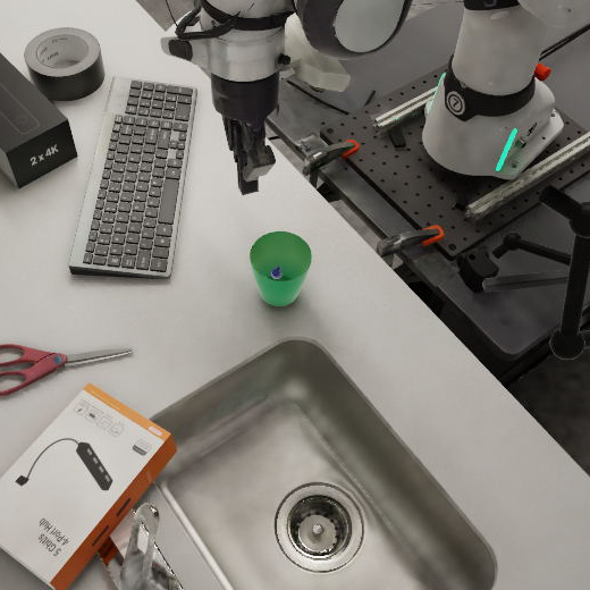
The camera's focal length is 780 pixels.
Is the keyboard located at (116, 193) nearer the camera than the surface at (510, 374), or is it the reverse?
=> keyboard located at (116, 193)
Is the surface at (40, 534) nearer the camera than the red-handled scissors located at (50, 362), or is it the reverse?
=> surface at (40, 534)
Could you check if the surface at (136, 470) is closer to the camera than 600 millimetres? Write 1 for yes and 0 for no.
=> 0
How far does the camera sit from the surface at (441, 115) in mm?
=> 1125
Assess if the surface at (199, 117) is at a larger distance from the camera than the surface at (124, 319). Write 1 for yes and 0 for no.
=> 1
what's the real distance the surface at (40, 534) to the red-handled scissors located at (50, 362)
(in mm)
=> 229
